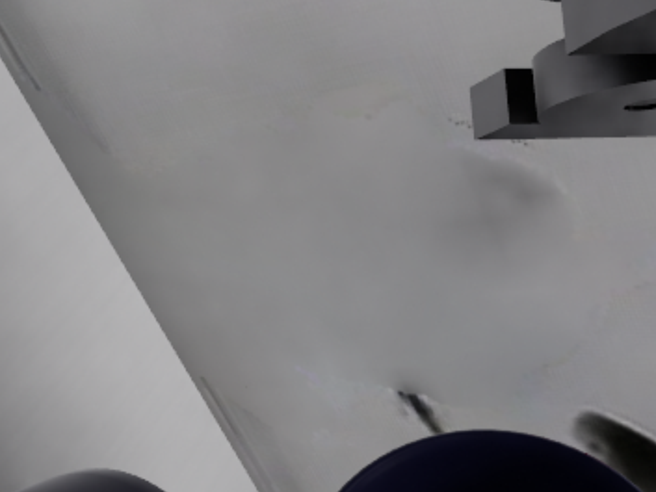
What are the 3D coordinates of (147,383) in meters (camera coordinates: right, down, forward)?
(-0.078, 0.060, 0.453)

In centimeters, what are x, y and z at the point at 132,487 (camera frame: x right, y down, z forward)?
(-5.6, 7.0, 30.0)

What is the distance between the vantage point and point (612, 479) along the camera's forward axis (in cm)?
23.9

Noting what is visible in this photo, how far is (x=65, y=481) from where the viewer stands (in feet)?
0.962

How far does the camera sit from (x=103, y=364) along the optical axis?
432 millimetres

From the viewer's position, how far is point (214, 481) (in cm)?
48.4

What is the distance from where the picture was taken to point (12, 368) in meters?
0.392

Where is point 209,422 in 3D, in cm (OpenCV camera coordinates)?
(-5.5, 8.2, 48.4)

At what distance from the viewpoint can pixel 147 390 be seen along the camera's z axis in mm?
453

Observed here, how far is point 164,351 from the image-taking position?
1.521 ft

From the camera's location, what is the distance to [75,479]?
296 mm

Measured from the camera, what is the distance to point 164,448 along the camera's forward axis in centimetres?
45.8
